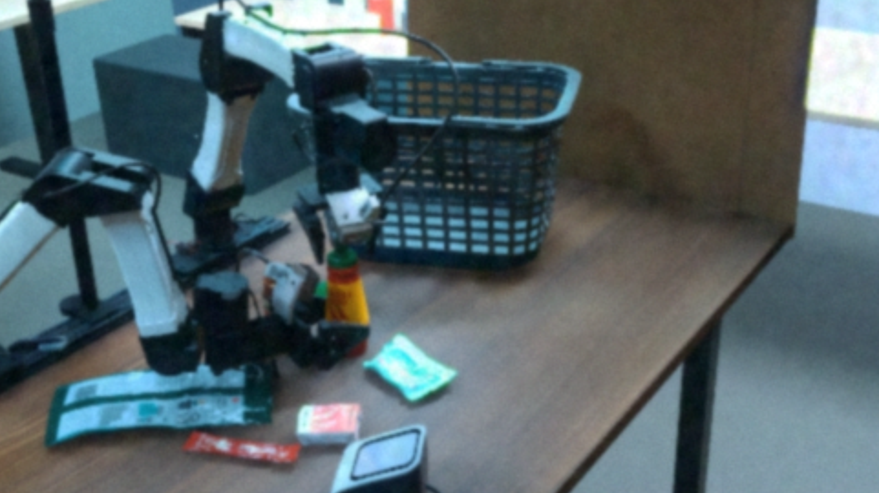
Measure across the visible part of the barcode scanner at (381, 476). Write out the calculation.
True size ~ 10.3 cm
Opposite edges: (336, 476), (427, 476)
Apparent size = 427 - 336 = 91 px
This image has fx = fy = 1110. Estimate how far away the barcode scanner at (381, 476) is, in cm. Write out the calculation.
Depth = focal length * true size / apparent size = 1110 * 10.3 / 91 = 125.6 cm
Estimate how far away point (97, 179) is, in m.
1.312
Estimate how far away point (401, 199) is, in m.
1.730
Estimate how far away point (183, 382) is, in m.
1.494
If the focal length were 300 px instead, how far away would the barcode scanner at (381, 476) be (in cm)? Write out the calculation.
Depth = focal length * true size / apparent size = 300 * 10.3 / 91 = 34.0 cm
